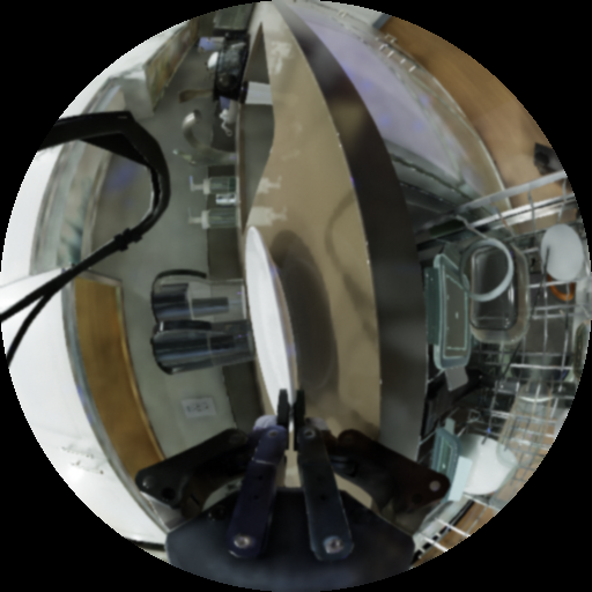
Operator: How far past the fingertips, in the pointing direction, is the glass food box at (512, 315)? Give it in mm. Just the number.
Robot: 22
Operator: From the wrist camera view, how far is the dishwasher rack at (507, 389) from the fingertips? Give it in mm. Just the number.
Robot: 356
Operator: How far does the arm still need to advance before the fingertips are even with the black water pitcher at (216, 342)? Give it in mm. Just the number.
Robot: 311
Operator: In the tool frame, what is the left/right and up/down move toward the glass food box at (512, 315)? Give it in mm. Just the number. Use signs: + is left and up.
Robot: -260, +46
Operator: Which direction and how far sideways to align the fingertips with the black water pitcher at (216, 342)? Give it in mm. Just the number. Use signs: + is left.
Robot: +185
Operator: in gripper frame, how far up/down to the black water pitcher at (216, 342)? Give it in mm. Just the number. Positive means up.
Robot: -91
